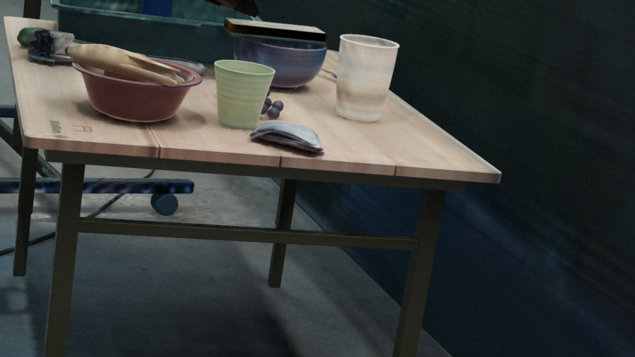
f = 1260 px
Q: quick q: the white cup at (356, 91) under 1 metre from the cam?
A: no
Q: Along the viewing direction, how far away is the folded cloth at (300, 135) in m? Roughly is fine. Tell me briefly.
A: Depth: 1.5 metres.
Q: What distance separates the light green cup at (241, 101) from the camera in m? Roughly is fine. Tell me briefly.
A: It's about 1.6 metres away.
Q: Given 4.2 metres, is the spot at (136, 25) nearer the camera than that?
A: yes
Q: How far from the camera would you say the spot at (210, 144) is in m? Roughly is fine. Tell me briefly.
A: 1.5 metres or so.
Q: Where along the depth axis is the spot at (438, 146), counting from the camera in m? Roughly is fine. Tell me briefly.
A: 1.7 metres.
Q: If you measured from the camera, would the spot at (319, 68) or the spot at (32, 9) be closer? Tell me briefly.
A: The closer one is the spot at (319, 68).
Q: Which is at less depth: the spot at (72, 169) or the spot at (300, 75)? Tell me briefly.
A: The spot at (72, 169).
